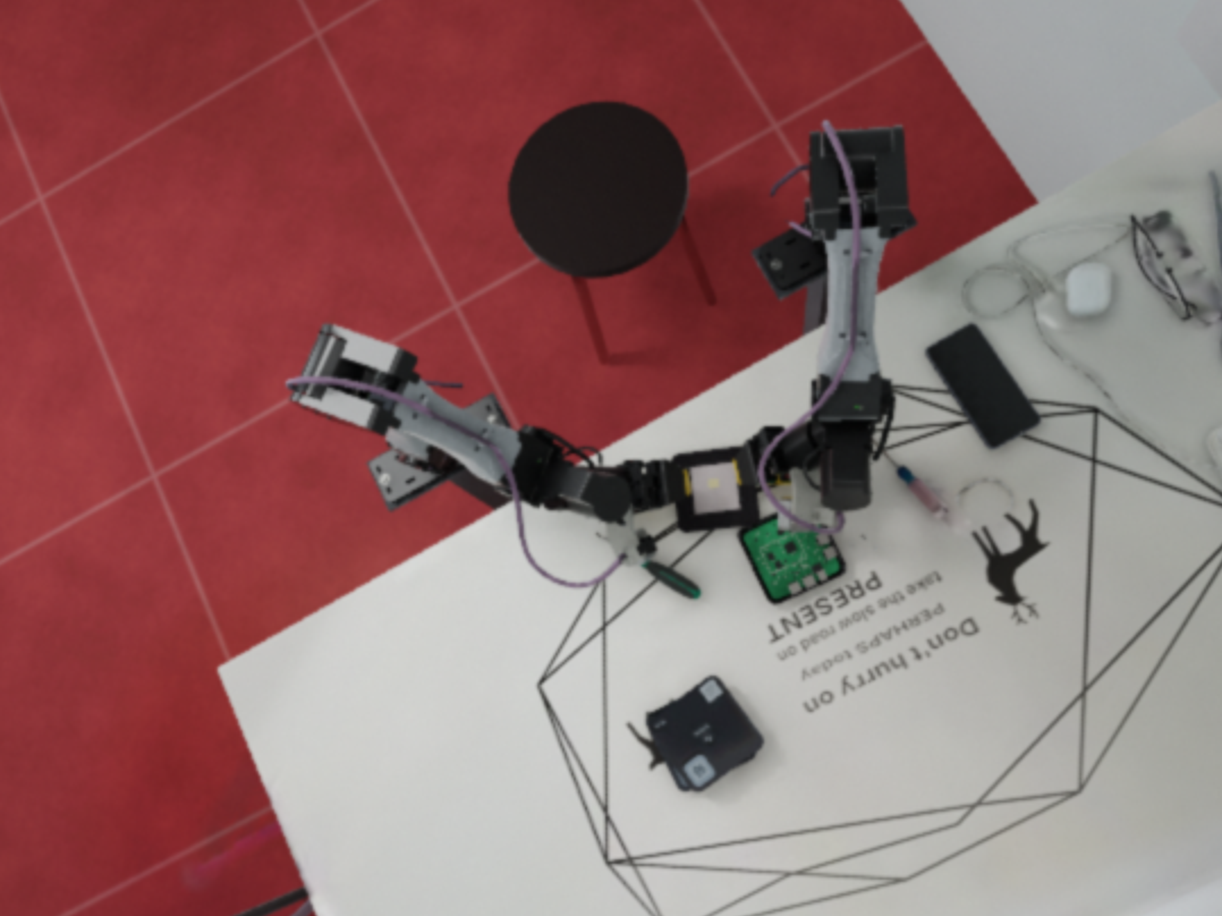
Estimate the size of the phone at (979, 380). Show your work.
Actual size ≈ 15.9 cm
Endpoints: (949, 335), (1017, 437)
Size in the image = √((1017 - 949)² + (437 - 335)²) = 123 px
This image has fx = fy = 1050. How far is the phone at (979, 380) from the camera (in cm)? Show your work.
Distance from the camera = focal length · actual size / size in the image = 1050 · 15.9 / 123 = 135.7 cm
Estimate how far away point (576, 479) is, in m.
1.218
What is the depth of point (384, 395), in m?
1.085
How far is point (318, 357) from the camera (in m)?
1.107
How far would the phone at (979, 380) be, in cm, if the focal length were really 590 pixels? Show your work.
Distance from the camera = focal length · actual size / size in the image = 590 · 15.9 / 123 = 76.3 cm
